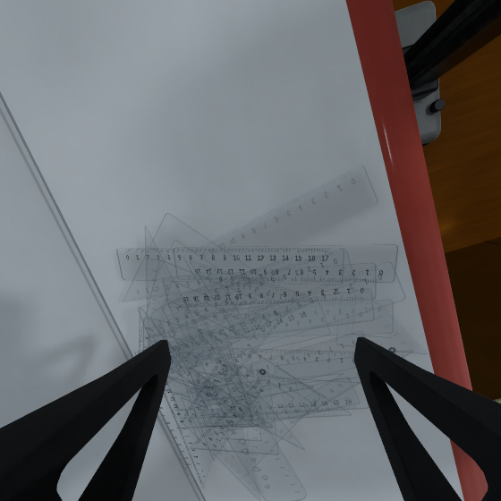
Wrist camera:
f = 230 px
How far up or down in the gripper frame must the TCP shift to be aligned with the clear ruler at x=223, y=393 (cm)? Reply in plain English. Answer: Viewed through the wrist-mounted camera, the clear ruler at x=223, y=393 is displaced vertically from the gripper's boresight by 10.6 centimetres down.
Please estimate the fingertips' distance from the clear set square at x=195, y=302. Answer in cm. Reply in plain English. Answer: The straight-line distance between the gripper tips and the clear set square at x=195, y=302 is 9.2 centimetres.
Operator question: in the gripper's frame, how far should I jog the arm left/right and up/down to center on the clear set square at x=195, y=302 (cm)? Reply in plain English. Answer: To line the gripper up with the clear set square at x=195, y=302 in its own frame, it should move 5.1 centimetres left and 2.1 centimetres down.
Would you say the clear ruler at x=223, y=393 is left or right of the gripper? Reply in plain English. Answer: In the photo, the clear ruler at x=223, y=393 is found to the left of the gripper.
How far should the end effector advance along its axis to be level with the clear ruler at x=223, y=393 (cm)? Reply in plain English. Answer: Ignoring sideways offset, the clear ruler at x=223, y=393 is ahead of the fingertips along the gripper's axis by 6.0 centimetres.
